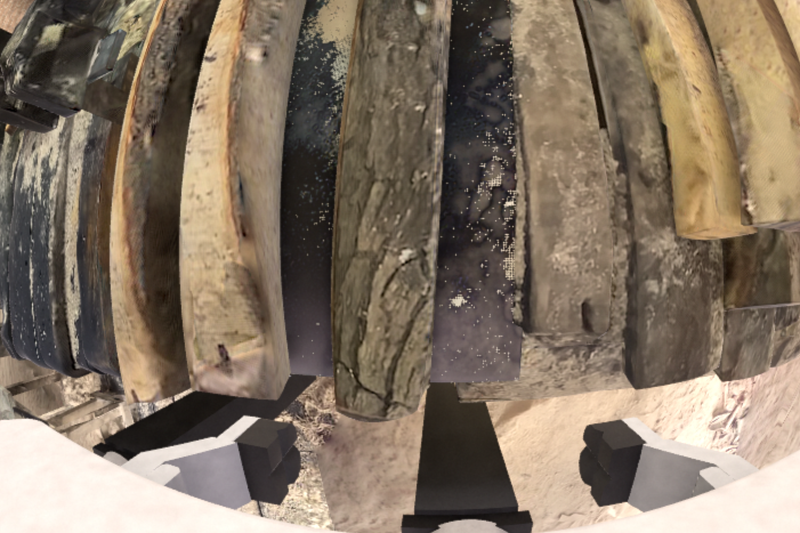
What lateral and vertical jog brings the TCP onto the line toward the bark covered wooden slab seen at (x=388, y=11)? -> The move is 0.060 m left and 0.339 m up.
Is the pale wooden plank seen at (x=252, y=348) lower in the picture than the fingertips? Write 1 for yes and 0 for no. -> 0.
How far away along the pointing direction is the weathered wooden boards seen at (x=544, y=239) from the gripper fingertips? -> Approx. 0.289 m.
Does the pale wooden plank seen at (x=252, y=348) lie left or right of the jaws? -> For the pale wooden plank seen at (x=252, y=348), it's left.
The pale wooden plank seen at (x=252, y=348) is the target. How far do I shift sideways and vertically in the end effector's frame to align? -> To line the gripper up with the pale wooden plank seen at (x=252, y=348) in its own frame, it should move 0.162 m left and 0.027 m down.
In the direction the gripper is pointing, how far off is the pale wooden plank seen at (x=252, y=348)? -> Approximately 0.183 m.
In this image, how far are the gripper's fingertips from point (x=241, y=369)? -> The fingertips are 0.258 m from point (x=241, y=369).
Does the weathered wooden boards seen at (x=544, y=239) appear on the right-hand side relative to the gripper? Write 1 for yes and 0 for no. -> 1
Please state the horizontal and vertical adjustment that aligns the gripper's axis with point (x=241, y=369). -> The in-plane displacement from the gripper axis to point (x=241, y=369) amounts to 0.176 m left and 0.047 m down.
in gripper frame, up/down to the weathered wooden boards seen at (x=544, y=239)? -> Moving 0.071 m up aligns it.
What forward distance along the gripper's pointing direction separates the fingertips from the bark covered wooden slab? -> Approximately 0.259 m.
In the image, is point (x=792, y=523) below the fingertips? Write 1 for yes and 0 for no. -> 1.
